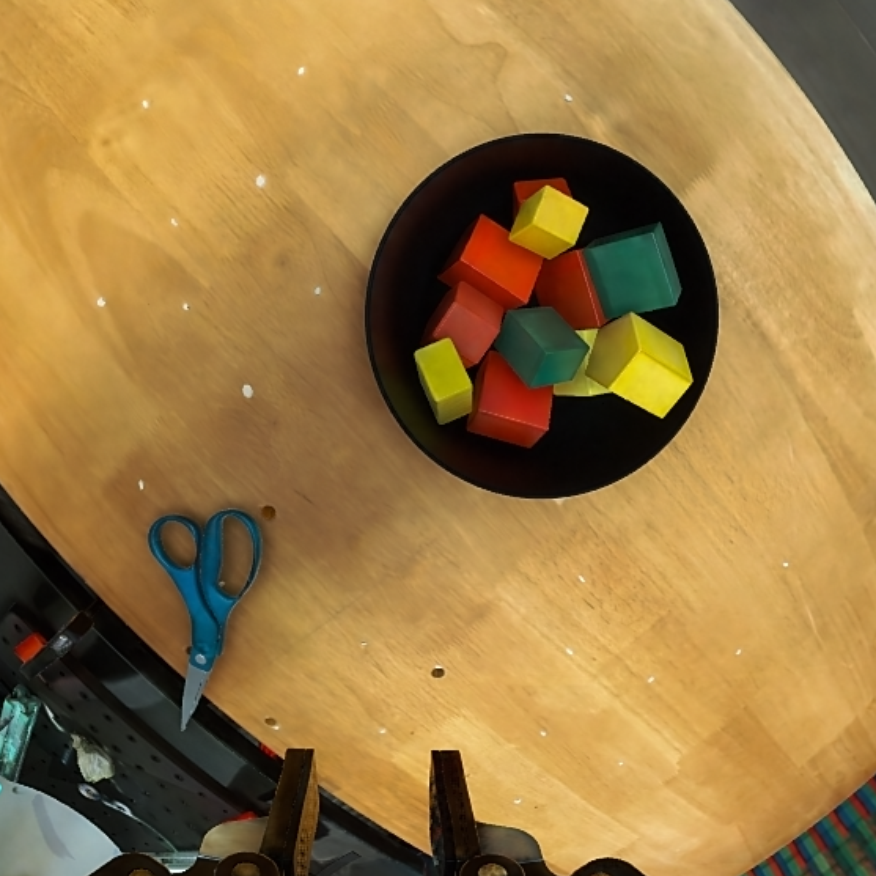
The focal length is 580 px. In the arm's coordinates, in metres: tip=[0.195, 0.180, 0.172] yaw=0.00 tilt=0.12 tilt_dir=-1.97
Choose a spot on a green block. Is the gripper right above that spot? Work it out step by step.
Green block: at (634, 276)
Going straight down, the gripper lands at: (399, 486)
Offset right in the picture ≈ 0.115 m
Offset up in the picture ≈ 0.124 m
Picture right, in the arm's axes = (cos(yaw), sin(yaw)) = (cos(0.00), sin(0.00)) = (1.000, 0.000)
Picture up, in the arm's axes = (-sin(yaw), cos(yaw)) = (0.000, 1.000)
Move = offset right · picture right + offset up · picture up = 0.115 · (1.000, 0.000) + 0.124 · (0.000, 1.000) = (0.115, 0.124) m
Goal = tip + move = (0.195, 0.180) + (0.115, 0.124) = (0.310, 0.304) m
Length of the move = √(0.115² + 0.124²) = 0.169 m
Lined up (within 0.02 m)? 0.169 ≥ 0.02, so no
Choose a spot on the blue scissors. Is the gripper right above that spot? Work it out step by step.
Blue scissors: at (206, 598)
Going straight down, the gripper lands at: (399, 486)
Offset right in the picture ≈ -0.125 m
Offset up in the picture ≈ -0.081 m
Picture right, in the arm's axes = (cos(yaw), sin(yaw)) = (cos(0.00), sin(0.00)) = (1.000, 0.000)
Picture up, in the arm's axes = (-sin(yaw), cos(yaw)) = (0.000, 1.000)
Move = offset right · picture right + offset up · picture up = -0.125 · (1.000, 0.000) + (-0.081) · (0.000, 1.000) = (-0.125, -0.081) m
Goal = tip + move = (0.195, 0.180) + (-0.125, -0.081) = (0.070, 0.099) m
Length of the move = √((-0.125)² + (-0.081)²) = 0.149 m
Lined up (within 0.02 m)? 0.149 ≥ 0.02, so no
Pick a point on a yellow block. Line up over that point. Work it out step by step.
Yellow block: at (447, 376)
Going straight down, the gripper lands at: (399, 486)
Offset right in the picture ≈ 0.023 m
Offset up in the picture ≈ 0.075 m
Picture right, in the arm's axes = (cos(yaw), sin(yaw)) = (cos(0.00), sin(0.00)) = (1.000, 0.000)
Picture up, in the arm's axes = (-sin(yaw), cos(yaw)) = (0.000, 1.000)
Move = offset right · picture right + offset up · picture up = 0.023 · (1.000, 0.000) + 0.075 · (0.000, 1.000) = (0.023, 0.075) m
Goal = tip + move = (0.195, 0.180) + (0.023, 0.075) = (0.218, 0.255) m
Length of the move = √(0.023² + 0.075²) = 0.078 m
Already lined up (within 0.02 m)? 0.078 ≥ 0.02, so no
